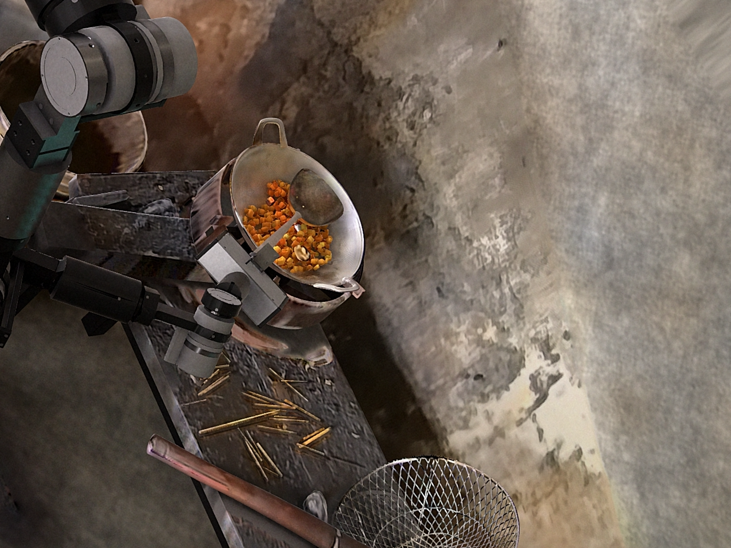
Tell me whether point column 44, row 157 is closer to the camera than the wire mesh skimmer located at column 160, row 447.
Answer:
yes
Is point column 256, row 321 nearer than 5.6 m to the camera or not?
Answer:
yes
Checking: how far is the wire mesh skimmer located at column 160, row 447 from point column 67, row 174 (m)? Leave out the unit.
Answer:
0.65
